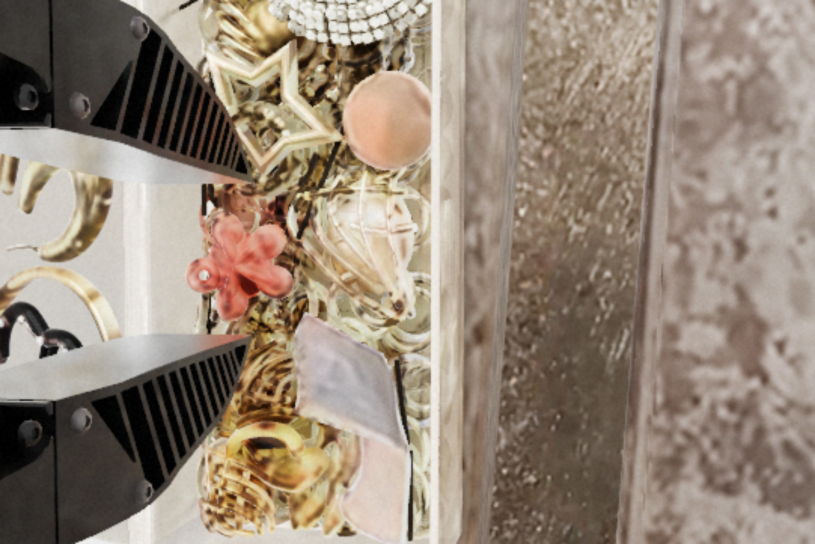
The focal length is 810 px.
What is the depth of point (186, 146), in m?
0.150
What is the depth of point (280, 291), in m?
0.189
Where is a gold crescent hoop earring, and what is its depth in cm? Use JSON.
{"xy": [98, 199], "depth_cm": 18.9}
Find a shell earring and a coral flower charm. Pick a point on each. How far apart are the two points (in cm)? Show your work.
Shell earring: at (369, 198), depth ~ 19.4 cm
Coral flower charm: at (252, 272), depth ~ 18.8 cm
Difference across the image ~ 3.2 cm
Depth difference = 19.4 - 18.8 = 0.6 cm
Straight-line distance = sqrt(difference across the image**2 + depth difference**2) = sqrt(3.2**2 + 0.6**2) = 3.3 cm
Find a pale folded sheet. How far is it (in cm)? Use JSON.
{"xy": [342, 400], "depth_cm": 18.7}
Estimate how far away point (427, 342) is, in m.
0.192
